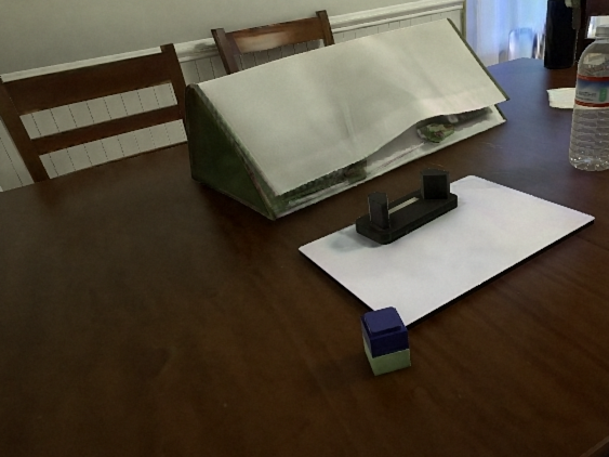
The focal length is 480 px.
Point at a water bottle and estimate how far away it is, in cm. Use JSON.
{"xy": [592, 83], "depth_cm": 63.8}
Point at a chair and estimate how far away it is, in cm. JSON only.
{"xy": [83, 81], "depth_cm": 116.3}
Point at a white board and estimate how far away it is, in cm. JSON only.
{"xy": [455, 250], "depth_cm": 53.9}
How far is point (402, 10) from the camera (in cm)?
185.0
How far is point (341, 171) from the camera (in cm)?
75.2
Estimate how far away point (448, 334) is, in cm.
43.3
